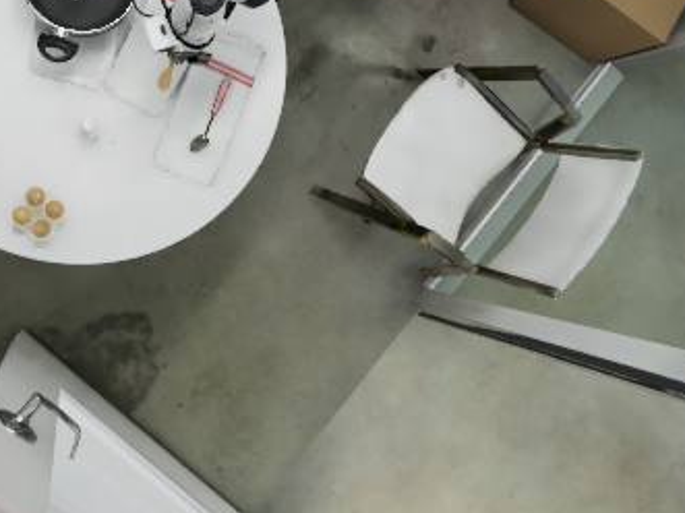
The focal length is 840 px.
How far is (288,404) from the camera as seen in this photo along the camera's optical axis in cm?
269.3

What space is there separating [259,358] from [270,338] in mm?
72

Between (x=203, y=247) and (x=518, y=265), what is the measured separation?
3.072 feet

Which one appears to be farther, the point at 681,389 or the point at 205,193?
the point at 205,193

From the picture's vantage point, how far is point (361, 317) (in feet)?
9.018

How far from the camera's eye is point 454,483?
2.881 metres

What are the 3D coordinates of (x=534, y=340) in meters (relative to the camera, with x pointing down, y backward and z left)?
(0.196, -2.083, -0.452)

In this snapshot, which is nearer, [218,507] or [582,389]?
[218,507]

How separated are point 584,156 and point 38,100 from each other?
1.424 m

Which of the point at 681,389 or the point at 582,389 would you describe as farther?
the point at 582,389

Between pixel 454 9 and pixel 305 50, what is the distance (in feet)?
1.742

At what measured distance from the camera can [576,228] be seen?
223.7 cm

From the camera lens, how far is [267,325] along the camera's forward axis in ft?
8.715

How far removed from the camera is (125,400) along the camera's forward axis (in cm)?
253.5

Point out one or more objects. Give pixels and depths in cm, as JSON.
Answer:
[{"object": "white chair", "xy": [466, 149], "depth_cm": 243.2}, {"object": "white towel", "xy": [243, 65], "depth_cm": 187.5}]

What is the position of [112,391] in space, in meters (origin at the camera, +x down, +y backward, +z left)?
(0.410, -2.522, 0.696)

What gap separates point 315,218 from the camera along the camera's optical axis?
2.682 m

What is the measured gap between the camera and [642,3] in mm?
2559
